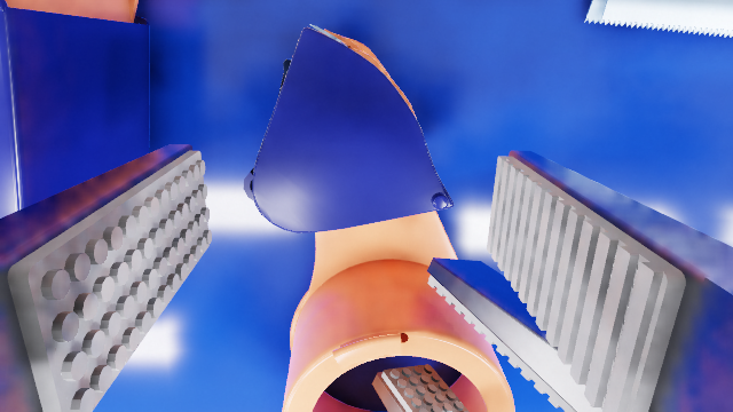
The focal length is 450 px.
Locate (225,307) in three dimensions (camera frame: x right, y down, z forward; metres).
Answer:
(-0.057, 0.041, 0.181)

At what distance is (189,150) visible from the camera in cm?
9.3

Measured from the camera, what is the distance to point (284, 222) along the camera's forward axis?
10.4 cm

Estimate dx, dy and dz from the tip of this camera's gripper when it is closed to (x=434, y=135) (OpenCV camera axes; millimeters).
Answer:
(27, -23, 58)

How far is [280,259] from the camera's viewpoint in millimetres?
174

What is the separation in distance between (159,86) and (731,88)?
0.198 meters

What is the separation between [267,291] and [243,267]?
1.4 cm

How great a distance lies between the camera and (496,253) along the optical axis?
0.096 metres

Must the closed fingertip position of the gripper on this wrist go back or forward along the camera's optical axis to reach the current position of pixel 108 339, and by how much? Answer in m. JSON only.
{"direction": "back", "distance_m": 0.044}

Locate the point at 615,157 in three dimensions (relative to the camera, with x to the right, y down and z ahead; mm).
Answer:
(91, -18, 165)

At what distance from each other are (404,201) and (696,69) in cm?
12.6

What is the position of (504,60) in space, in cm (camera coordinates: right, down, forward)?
(4.7, -4.9, 15.3)

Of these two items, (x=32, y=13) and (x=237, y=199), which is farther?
(x=237, y=199)

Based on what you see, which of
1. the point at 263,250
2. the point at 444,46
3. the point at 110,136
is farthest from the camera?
the point at 263,250

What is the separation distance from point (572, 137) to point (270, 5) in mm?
113

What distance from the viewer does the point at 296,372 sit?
0.462ft

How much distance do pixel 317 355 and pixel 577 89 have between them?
124 millimetres

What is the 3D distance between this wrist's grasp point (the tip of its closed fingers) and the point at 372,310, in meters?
0.053

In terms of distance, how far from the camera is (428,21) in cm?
14.8

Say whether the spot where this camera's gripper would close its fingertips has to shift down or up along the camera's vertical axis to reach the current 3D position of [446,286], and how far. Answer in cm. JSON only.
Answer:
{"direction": "down", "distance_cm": 2.5}

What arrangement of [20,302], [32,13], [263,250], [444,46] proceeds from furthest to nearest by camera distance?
1. [263,250]
2. [444,46]
3. [32,13]
4. [20,302]

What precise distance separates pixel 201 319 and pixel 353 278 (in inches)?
2.65

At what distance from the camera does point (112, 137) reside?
13.1 centimetres

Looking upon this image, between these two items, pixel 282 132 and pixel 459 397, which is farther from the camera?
pixel 459 397

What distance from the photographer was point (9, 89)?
0.090 meters

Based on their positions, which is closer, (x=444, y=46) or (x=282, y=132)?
(x=282, y=132)

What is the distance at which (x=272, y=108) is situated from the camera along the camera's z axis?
0.155 metres
